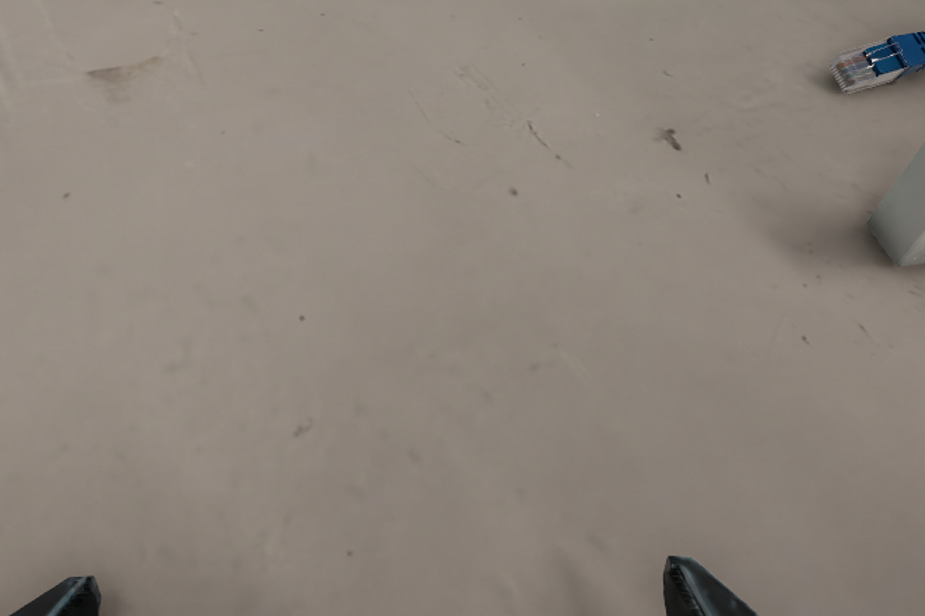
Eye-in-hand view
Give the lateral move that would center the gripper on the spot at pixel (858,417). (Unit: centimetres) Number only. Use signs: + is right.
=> +10.6
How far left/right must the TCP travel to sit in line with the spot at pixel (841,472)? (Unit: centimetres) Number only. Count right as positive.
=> +9.8
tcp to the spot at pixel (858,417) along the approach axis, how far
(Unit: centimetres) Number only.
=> 6.7
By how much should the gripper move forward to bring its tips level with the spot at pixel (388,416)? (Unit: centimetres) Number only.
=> 5.6
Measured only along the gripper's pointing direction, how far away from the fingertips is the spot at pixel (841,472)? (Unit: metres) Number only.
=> 0.053
